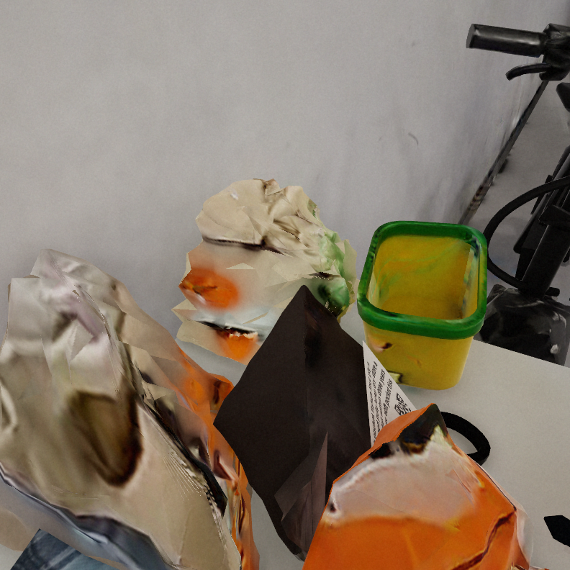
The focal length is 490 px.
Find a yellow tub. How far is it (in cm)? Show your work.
Position in the image: (432, 282)
Edge pixels: (415, 387), (426, 221)
Span in the image = √((426 − 415)² + (387 − 221)²) = 166 px
True span ≈ 15.0 cm
Distance from the camera = focal length × true span / span in the image = 490 × 15.0 / 166 = 44.3 cm
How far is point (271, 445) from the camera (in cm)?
30.4
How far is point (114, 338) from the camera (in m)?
0.303
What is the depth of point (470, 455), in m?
0.364
